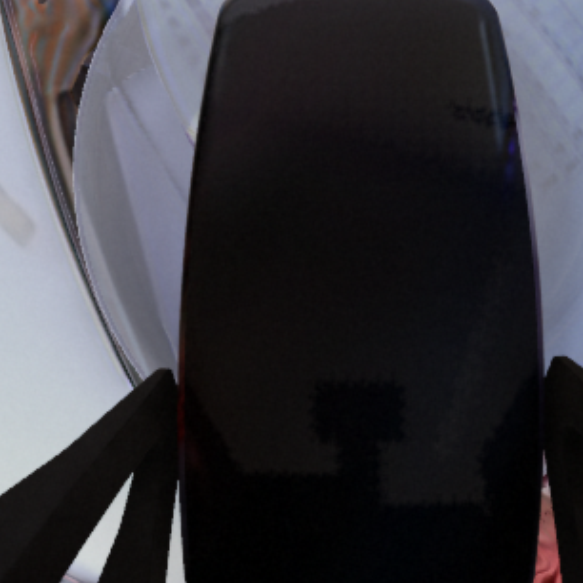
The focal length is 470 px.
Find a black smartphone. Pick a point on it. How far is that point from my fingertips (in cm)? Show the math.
Where the fingertips would meet: at (364, 383), depth ≈ 9.9 cm
Black smartphone: at (315, 199), depth ≈ 10.1 cm
Ahead = object depth - fingertip depth = 10.1 - 9.9 = 0.2 cm
Right of the fingertips ≈ -1.1 cm
Down from the fingertips ≈ -4.1 cm
Total distance = sqrt(ahead^2 + right^2 + down^2) = sqrt(0.2^2 + (-1.1)^2 + (-4.1)^2) = 4.2 cm
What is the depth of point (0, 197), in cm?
17.3
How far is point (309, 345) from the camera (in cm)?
9.7
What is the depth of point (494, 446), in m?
0.095
